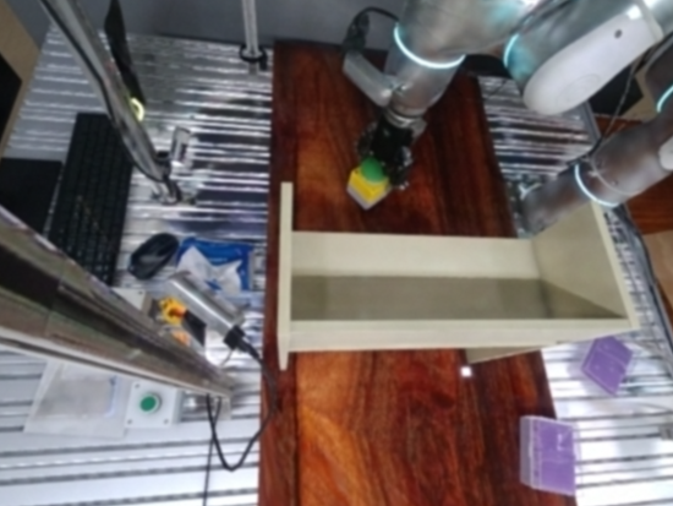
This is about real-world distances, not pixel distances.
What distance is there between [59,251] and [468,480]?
755 mm

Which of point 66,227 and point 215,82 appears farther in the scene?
point 215,82

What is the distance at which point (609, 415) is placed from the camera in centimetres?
73.7

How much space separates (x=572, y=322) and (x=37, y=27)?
4.482 ft

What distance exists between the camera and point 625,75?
4.254 ft

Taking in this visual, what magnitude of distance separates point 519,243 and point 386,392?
375 mm

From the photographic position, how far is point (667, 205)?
1.127m

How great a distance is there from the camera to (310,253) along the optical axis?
49.1cm

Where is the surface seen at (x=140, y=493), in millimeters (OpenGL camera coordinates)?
(-324, -399, -570)

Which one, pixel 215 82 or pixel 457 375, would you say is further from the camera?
pixel 215 82

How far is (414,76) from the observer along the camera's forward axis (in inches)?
19.08

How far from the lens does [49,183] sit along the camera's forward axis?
2.479 ft

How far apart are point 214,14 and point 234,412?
972 mm

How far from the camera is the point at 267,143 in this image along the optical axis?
0.882 metres

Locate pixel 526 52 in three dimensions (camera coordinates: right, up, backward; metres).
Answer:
(0.219, 0.228, -0.408)

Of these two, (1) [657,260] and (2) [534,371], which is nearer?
(2) [534,371]

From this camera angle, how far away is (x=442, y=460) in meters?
0.647

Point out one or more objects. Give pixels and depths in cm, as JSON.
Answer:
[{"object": "purple pipette tip box", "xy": [550, 456], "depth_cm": 61.8}, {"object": "cream wooden shelf", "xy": [353, 309], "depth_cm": 46.7}, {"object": "black computer mouse", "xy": [169, 246], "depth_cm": 71.5}]
